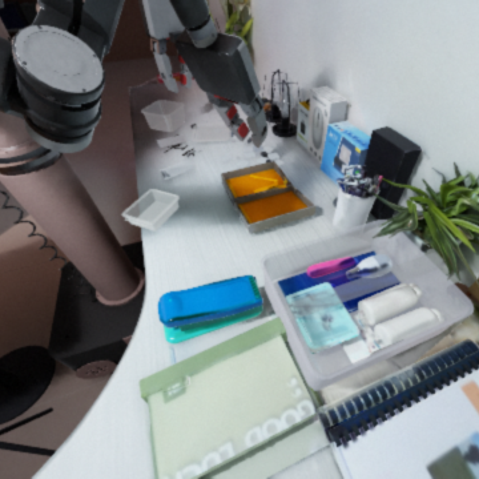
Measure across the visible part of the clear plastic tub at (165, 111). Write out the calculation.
True span ≈ 14.7 cm
Edge pixels: (143, 115), (184, 115)
Span in the image = 184 - 143 = 41 px
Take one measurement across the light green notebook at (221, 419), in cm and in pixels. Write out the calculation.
True span ≈ 22.1 cm
Edge pixels: (151, 451), (305, 382)
Span in the image = sqrt((305 - 151)^2 + (451 - 382)^2) = 169 px
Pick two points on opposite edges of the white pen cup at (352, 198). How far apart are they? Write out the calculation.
True span ≈ 7.5 cm
Edge pixels: (338, 197), (373, 201)
Span in the image = sqrt((373 - 338)^2 + (201 - 197)^2) = 35 px
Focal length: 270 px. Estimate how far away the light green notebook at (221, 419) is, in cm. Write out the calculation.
Distance = focal length * true span / span in the image = 270 * 22.1 / 169 = 35.3 cm
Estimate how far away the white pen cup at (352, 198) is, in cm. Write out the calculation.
Distance = focal length * true span / span in the image = 270 * 7.5 / 35 = 57.9 cm
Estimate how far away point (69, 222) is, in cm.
77.9
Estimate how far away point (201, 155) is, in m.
0.92
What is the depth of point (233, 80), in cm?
49.8
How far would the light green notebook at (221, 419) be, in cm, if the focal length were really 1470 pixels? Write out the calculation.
Distance = focal length * true span / span in the image = 1470 * 22.1 / 169 = 192.2 cm
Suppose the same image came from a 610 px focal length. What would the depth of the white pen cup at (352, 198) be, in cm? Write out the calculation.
Distance = focal length * true span / span in the image = 610 * 7.5 / 35 = 130.7 cm
